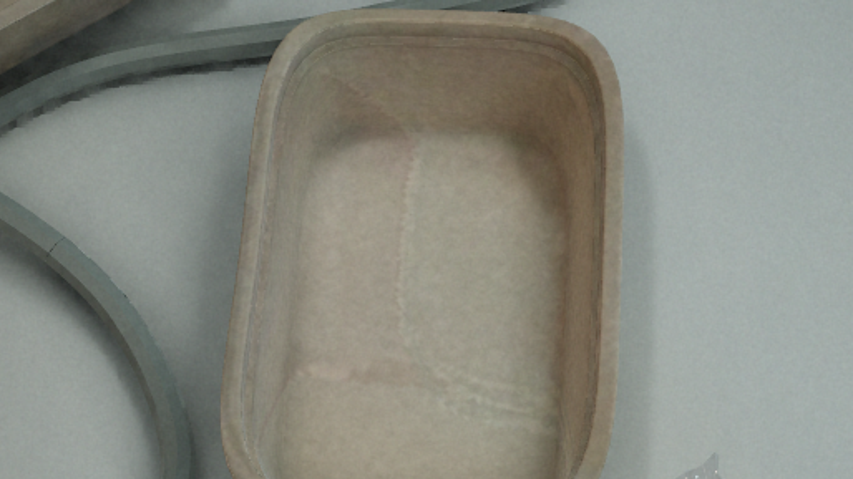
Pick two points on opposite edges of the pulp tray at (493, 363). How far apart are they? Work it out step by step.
Physical size ≈ 11.0 cm
Opposite edges: (236, 277), (620, 293)
Size in the image = sqrt((620 - 236)^2 + (293 - 277)^2) = 384 px
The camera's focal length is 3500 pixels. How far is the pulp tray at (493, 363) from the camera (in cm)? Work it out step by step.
Depth = focal length * physical size / size in the image = 3500 * 11.0 / 384 = 100.3 cm
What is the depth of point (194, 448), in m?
1.021
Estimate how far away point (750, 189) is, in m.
1.084
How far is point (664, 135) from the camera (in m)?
1.095
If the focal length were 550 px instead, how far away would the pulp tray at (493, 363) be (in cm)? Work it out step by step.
Depth = focal length * physical size / size in the image = 550 * 11.0 / 384 = 15.8 cm
